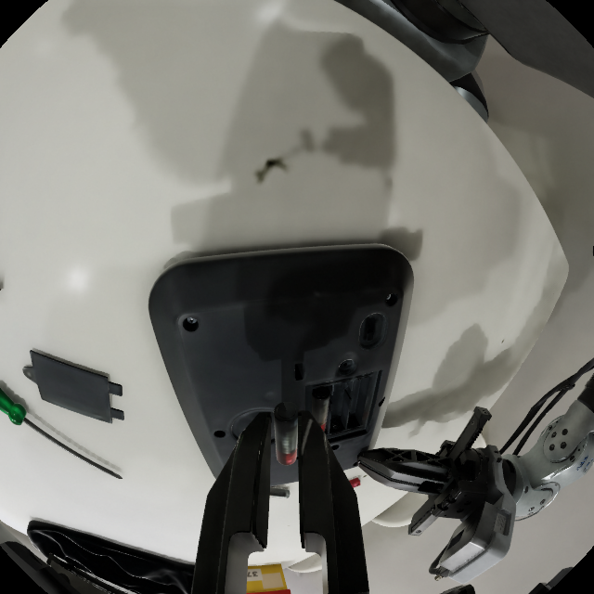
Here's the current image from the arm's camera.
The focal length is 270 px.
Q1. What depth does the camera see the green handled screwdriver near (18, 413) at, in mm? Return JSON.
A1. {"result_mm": 107}

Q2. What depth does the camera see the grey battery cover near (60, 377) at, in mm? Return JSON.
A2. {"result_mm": 116}

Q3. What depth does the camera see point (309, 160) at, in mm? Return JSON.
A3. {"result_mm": 109}

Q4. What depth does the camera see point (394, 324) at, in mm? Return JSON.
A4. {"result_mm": 129}

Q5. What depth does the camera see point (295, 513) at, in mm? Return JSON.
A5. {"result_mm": 255}

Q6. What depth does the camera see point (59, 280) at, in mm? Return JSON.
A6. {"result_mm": 100}

